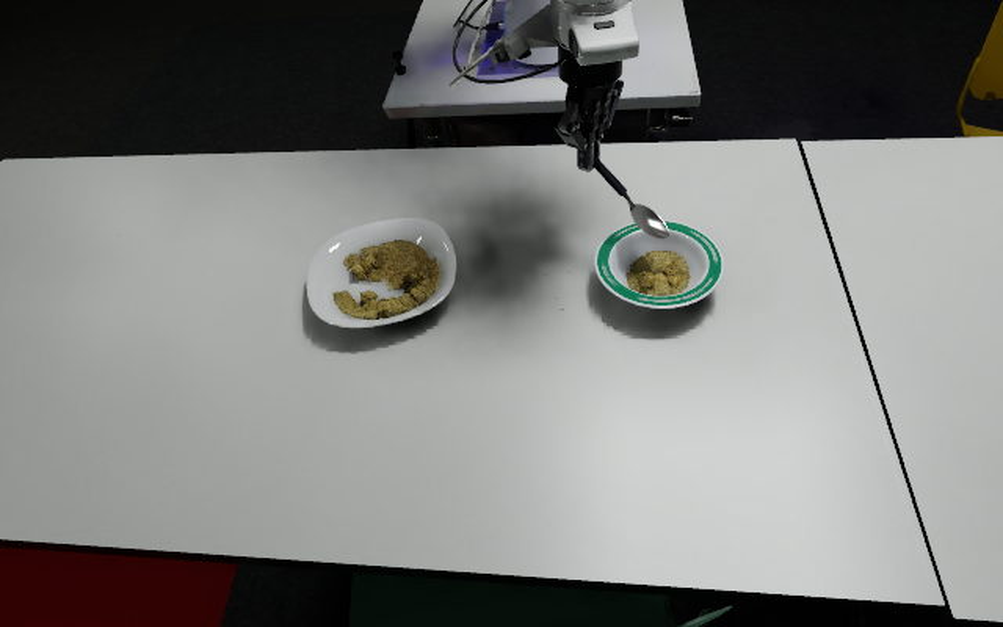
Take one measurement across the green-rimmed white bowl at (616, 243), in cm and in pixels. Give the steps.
True size ≈ 16.7 cm
Edges: (594, 264), (723, 264)
Size in pixels = 723 − 594 = 129 px
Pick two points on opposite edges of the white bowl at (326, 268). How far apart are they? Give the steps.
True size ≈ 21.3 cm
Edges: (307, 291), (455, 254)
Size in pixels = √((455 − 307)² + (291 − 254)²) = 153 px
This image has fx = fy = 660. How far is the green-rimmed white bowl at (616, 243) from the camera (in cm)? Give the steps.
Depth = focal length × true size / size in pixels = 660 × 16.7 / 129 = 85.4 cm
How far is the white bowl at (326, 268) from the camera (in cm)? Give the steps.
Depth = focal length × true size / size in pixels = 660 × 21.3 / 153 = 91.9 cm
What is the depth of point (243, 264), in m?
1.03
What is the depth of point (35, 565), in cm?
104.1
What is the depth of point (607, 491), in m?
0.72
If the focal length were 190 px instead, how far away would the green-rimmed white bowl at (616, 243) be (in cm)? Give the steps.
Depth = focal length × true size / size in pixels = 190 × 16.7 / 129 = 24.6 cm
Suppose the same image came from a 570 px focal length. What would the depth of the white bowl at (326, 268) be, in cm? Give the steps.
Depth = focal length × true size / size in pixels = 570 × 21.3 / 153 = 79.4 cm
